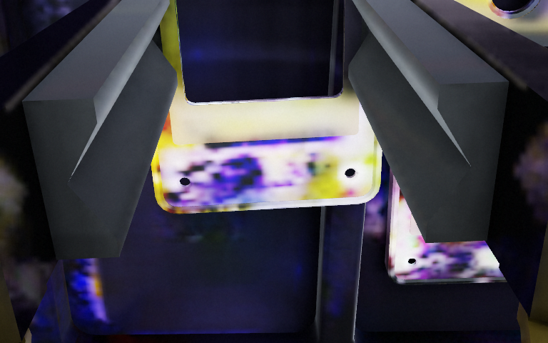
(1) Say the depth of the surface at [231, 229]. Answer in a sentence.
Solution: From the viewpoint of this photo, the surface at [231, 229] is 18.6 cm away.
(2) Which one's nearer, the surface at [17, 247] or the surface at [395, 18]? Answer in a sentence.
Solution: The surface at [17, 247] and the surface at [395, 18] differ in depth, and the closer of them is the surface at [17, 247].
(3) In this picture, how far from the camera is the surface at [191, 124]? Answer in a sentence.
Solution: From where the picture was taken, the surface at [191, 124] is about 13.9 cm away.
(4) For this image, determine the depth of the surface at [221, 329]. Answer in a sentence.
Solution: The surface at [221, 329] appears at a camera distance of 20.2 cm.
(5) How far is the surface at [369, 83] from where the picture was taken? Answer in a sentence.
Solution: The range from the camera to the surface at [369, 83] is 11.6 cm.
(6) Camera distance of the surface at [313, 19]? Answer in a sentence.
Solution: Relative to the camera, the surface at [313, 19] sits at a depth of 15.9 cm.
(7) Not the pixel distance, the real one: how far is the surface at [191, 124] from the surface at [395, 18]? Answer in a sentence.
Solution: The 3D distance between the surface at [191, 124] and the surface at [395, 18] comes to 5.8 cm.
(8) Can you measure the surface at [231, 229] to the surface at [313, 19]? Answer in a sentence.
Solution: From the surface at [231, 229] to the surface at [313, 19] it is 6.6 cm.
